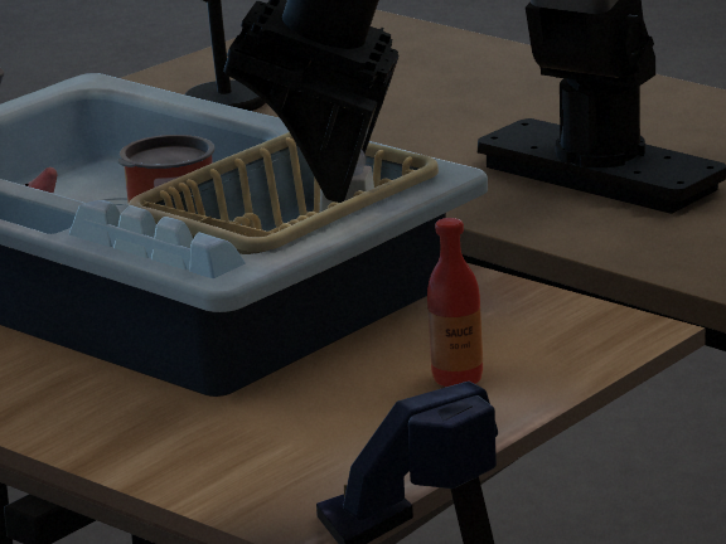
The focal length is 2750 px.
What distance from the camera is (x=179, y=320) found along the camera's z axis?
173.1 cm

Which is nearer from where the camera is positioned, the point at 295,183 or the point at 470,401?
the point at 470,401

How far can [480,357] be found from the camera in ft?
5.71

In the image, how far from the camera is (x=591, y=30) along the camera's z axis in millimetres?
2055

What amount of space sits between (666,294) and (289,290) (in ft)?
1.07

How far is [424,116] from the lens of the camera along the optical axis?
2317mm

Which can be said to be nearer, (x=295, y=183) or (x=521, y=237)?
(x=295, y=183)

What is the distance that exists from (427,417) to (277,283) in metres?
0.20

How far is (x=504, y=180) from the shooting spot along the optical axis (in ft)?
7.11

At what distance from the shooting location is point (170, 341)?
5.727 ft

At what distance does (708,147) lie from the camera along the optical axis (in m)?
2.21

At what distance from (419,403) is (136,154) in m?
0.45

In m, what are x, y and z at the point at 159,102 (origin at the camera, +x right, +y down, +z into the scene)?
(-0.150, -0.125, 2.031)

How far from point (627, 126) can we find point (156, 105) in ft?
1.21

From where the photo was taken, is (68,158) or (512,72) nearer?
(68,158)

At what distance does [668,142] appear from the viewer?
223.0 centimetres

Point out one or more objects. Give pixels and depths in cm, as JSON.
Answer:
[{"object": "blue clamp", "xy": [414, 432], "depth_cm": 155.1}, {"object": "yellow dish rack", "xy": [253, 239], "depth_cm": 174.3}]

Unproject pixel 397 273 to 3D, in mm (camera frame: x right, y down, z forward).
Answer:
(23, 1, 1844)
